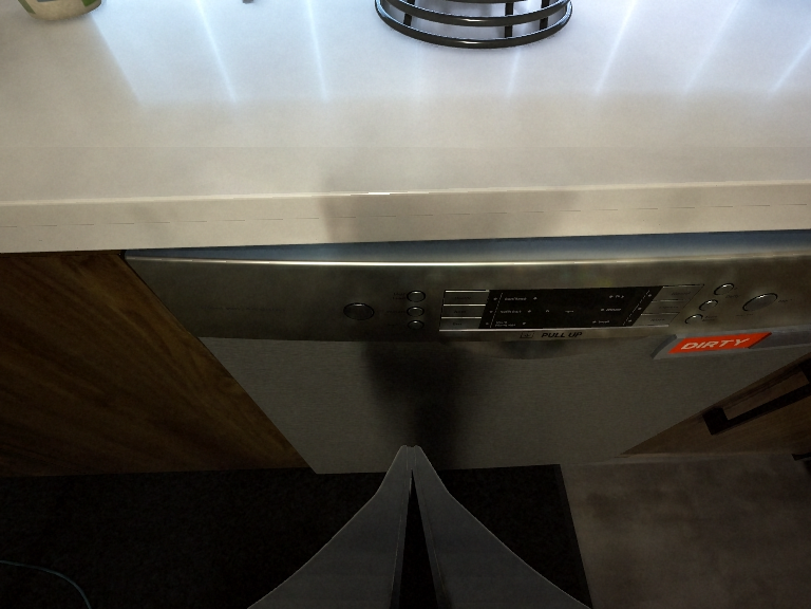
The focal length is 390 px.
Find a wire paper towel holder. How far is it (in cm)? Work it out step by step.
Location: (434, 39)
Edge pixels: (386, 24), (567, 24)
Size in pixels = 567 - 386 = 181 px
True size ≈ 14.4 cm
Distance from the camera = focal length · true size / size in pixels = 390 · 14.4 / 181 = 31.0 cm
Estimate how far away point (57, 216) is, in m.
0.211
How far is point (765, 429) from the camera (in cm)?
68.8
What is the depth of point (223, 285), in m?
0.261
